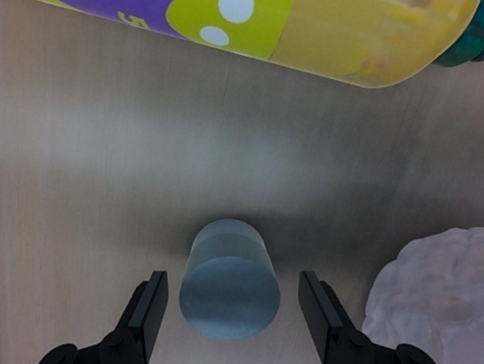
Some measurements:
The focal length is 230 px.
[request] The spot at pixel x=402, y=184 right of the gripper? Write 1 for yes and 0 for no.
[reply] 1
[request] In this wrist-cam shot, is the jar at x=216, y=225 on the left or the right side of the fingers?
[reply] left
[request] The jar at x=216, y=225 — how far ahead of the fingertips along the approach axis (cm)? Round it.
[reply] 2 centimetres
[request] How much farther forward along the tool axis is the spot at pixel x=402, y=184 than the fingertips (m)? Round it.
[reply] 0.03 metres
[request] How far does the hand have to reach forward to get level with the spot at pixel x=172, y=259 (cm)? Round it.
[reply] 3 centimetres
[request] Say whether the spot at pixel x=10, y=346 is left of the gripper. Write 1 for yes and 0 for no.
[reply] 1
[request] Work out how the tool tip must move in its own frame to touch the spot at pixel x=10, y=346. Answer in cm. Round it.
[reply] 18 centimetres to the left, 8 centimetres down and 3 centimetres forward
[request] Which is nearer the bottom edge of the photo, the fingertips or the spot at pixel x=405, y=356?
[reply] the spot at pixel x=405, y=356
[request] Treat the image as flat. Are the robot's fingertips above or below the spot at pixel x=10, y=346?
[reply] above
